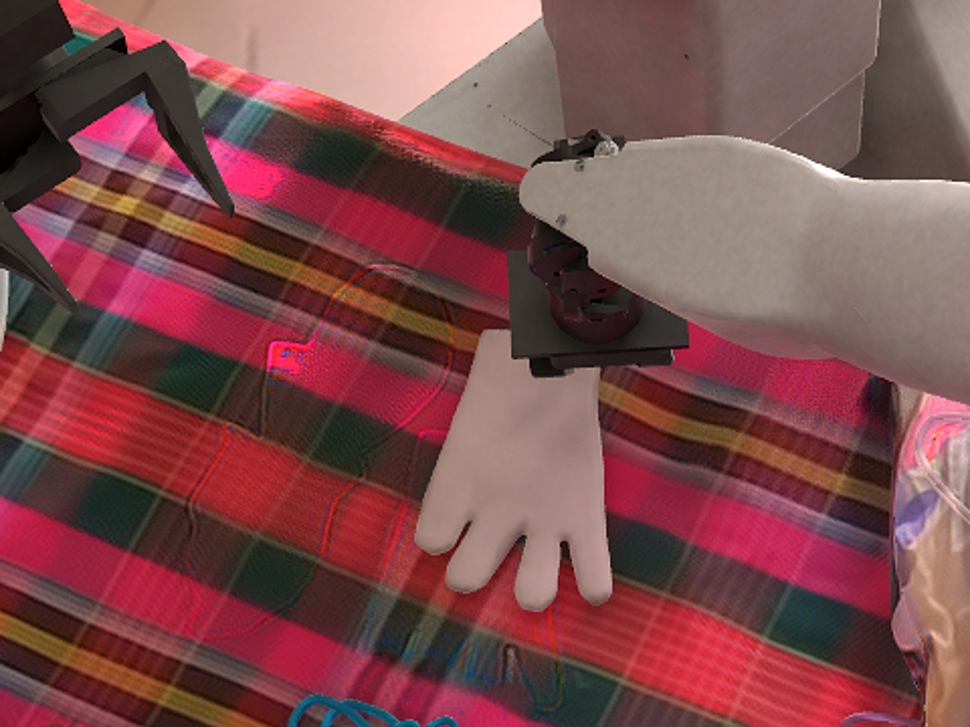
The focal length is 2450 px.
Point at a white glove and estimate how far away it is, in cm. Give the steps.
Position in the image: (500, 479)
Edges: (442, 450), (603, 492)
Apparent span = √((603 - 442)² + (492 - 450)²) = 166 px
Real span ≈ 10.2 cm
Depth = focal length × real span / apparent span = 2450 × 10.2 / 166 = 150.5 cm
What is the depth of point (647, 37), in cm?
158.0
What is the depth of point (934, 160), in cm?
178.2
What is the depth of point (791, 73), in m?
1.61
